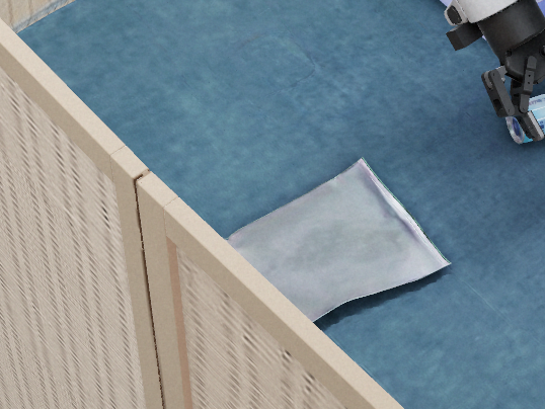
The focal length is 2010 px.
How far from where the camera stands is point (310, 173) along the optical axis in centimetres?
266.4

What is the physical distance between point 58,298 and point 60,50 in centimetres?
101.9

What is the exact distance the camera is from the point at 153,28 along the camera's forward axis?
2.812 metres

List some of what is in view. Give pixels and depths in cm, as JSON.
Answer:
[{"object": "frosted plastic bag", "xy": [338, 256], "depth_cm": 253.7}]

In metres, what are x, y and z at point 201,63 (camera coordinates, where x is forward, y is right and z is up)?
(2.775, -0.099, 0.195)

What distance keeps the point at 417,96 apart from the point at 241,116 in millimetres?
243

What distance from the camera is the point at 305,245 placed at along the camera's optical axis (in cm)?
254.0

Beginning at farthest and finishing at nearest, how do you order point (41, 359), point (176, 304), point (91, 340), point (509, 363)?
point (509, 363), point (41, 359), point (91, 340), point (176, 304)

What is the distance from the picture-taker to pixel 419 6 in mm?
2838

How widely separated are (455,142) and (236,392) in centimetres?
117.2

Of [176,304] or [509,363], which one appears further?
[509,363]

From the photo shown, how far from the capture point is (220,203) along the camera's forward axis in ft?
8.642

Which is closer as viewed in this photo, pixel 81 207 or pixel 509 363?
pixel 81 207

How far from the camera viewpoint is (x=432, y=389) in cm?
247.0

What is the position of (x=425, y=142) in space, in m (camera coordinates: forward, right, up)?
(2.695, 0.206, 0.084)

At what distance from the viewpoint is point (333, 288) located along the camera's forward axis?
8.247ft

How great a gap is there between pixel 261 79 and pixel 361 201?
0.258 meters

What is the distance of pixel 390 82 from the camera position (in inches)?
108.51
